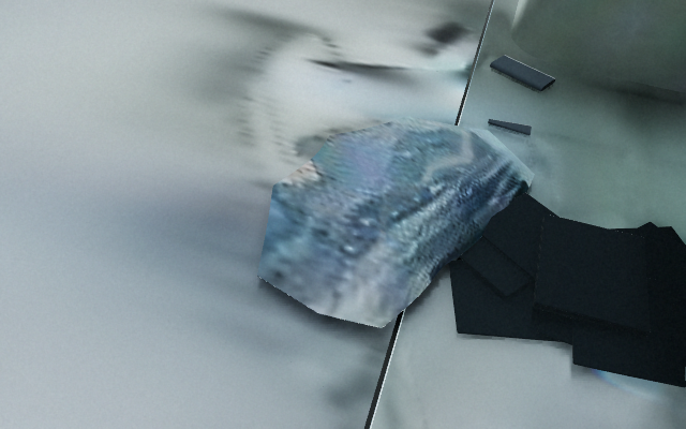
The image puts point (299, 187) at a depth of 20.5 cm.
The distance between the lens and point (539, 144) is 24.3 cm.
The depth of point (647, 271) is 18.8 cm.
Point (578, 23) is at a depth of 28.6 cm.
